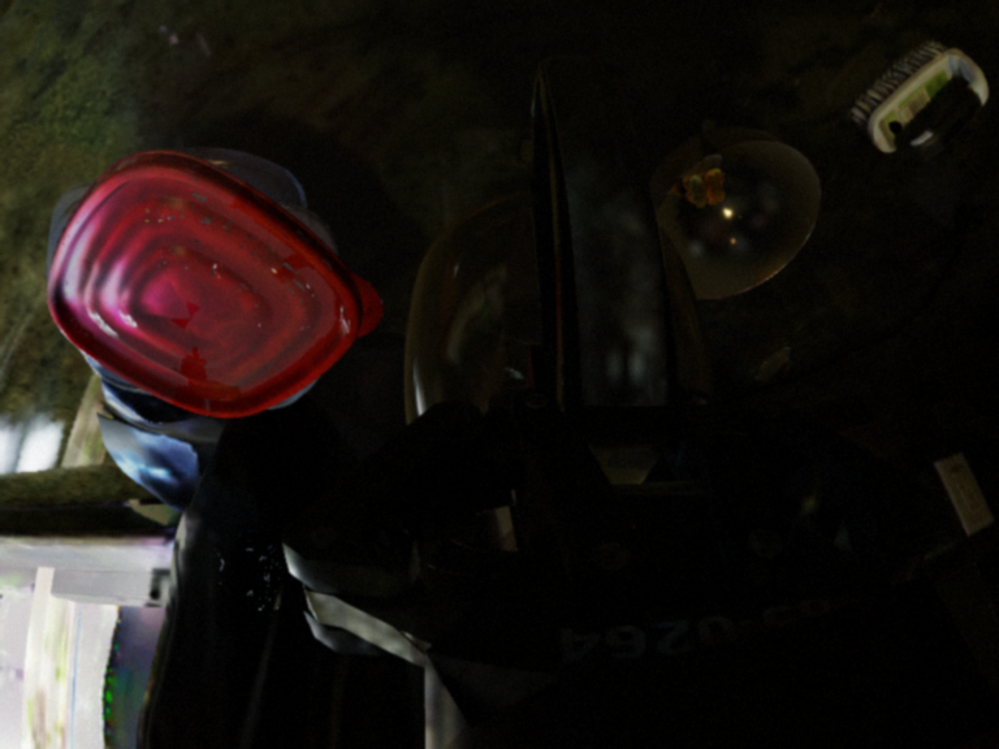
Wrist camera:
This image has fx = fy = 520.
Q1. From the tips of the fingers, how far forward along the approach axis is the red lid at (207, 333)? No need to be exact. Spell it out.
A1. Six centimetres.

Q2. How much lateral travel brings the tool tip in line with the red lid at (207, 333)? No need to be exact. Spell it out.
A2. Left: eighteen centimetres.

